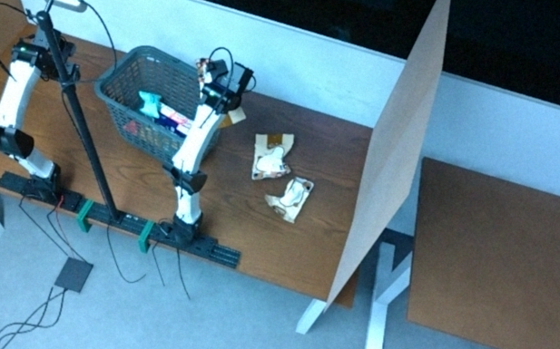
What's the depth to pixel [387, 108]?
Approx. 1.86 meters.
What's the range from the camera to pixel [9, 334]?
Approx. 2.06 meters.
If I'm looking through this camera, how far away is the grey plastic basket at [191, 72]?
Approx. 1.72 meters.
distance camera pixel [386, 142]
Approx. 1.61 meters.
Say how far pixel [386, 142] is from the grey plastic basket at [191, 72].
Approx. 0.74 meters.
Measure how much further back pixel [541, 187] is relative to pixel [478, 262].
Approx. 0.30 meters.
What distance is there between pixel [9, 334] and pixel [387, 108]?
Approx. 1.89 meters.
